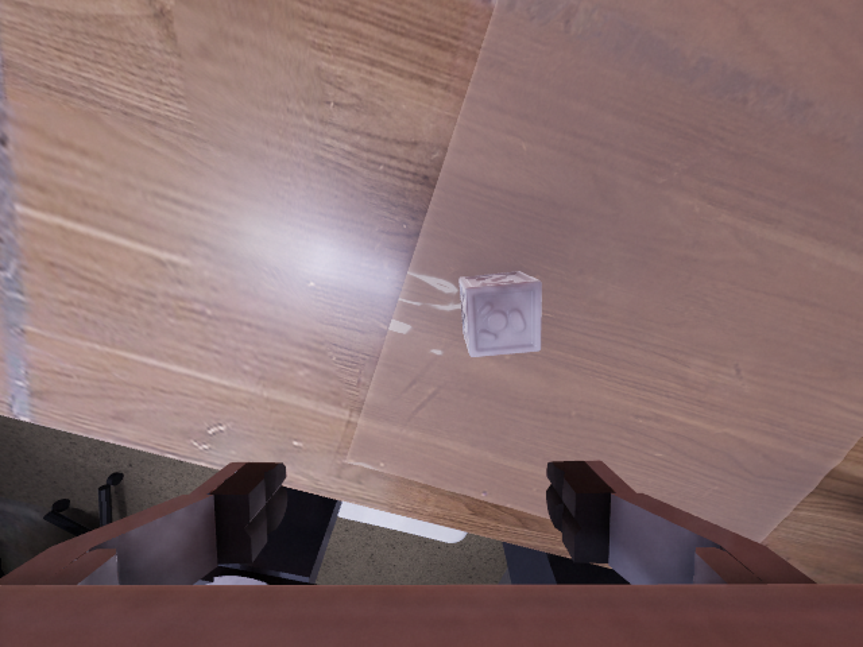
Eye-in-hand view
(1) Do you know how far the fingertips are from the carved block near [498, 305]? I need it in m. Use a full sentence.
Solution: The carved block near [498, 305] sits 0.139 m from the gripper's fingertips.
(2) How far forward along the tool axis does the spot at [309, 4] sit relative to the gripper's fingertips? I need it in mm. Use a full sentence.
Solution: Along the tool axis, the spot at [309, 4] sits beyond the tool tip by 123 mm.
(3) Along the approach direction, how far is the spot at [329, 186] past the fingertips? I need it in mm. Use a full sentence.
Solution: In the pointing direction, the distance still to close between the jaws and the spot at [329, 186] is 150 mm.
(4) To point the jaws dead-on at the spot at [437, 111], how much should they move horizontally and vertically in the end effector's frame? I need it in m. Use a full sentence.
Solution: The gripper should go 0.008 m to the right and 0.196 m up.
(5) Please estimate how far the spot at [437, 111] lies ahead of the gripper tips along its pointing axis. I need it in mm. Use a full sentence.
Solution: Ignoring sideways offset, the spot at [437, 111] is ahead of the fingertips along the gripper's axis by 138 mm.
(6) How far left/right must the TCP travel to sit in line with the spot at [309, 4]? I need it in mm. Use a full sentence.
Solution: Compared with the fingertips, the spot at [309, 4] sits off to the side by 78 mm to the left.
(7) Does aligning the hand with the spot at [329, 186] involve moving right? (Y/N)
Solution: N.
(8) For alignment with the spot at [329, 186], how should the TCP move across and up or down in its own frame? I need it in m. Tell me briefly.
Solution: Move 0.077 m to the left and 0.147 m up.
